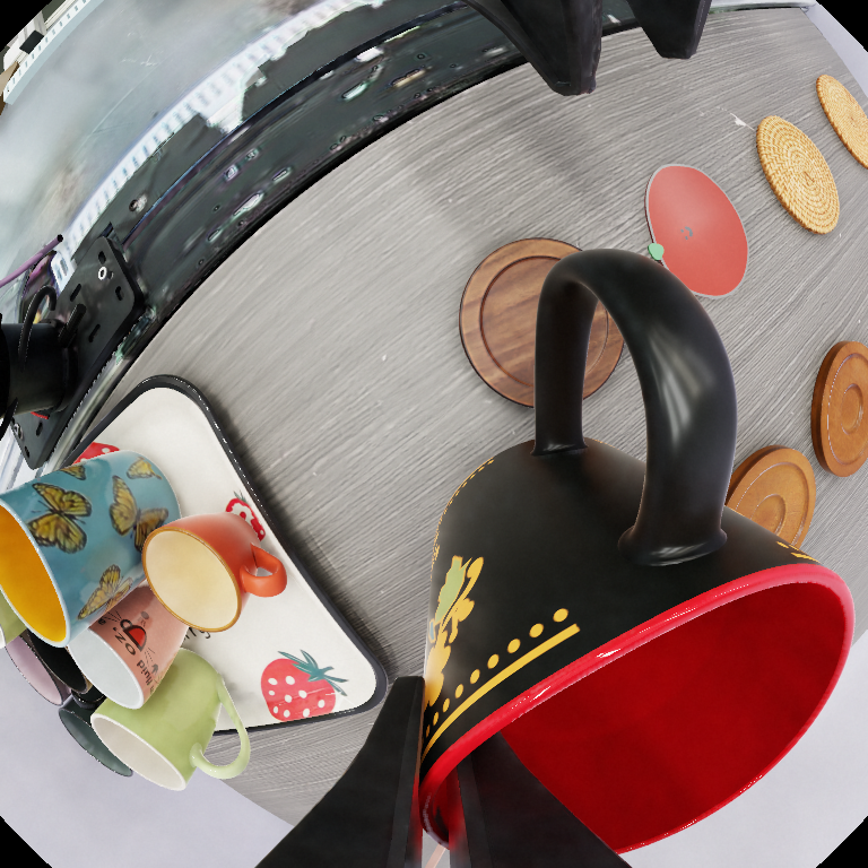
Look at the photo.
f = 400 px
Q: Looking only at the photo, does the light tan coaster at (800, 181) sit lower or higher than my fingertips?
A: higher
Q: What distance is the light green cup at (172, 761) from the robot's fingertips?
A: 23.1 centimeters
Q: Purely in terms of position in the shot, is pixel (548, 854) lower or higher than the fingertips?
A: lower
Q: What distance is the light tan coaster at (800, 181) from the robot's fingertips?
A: 38.1 centimeters
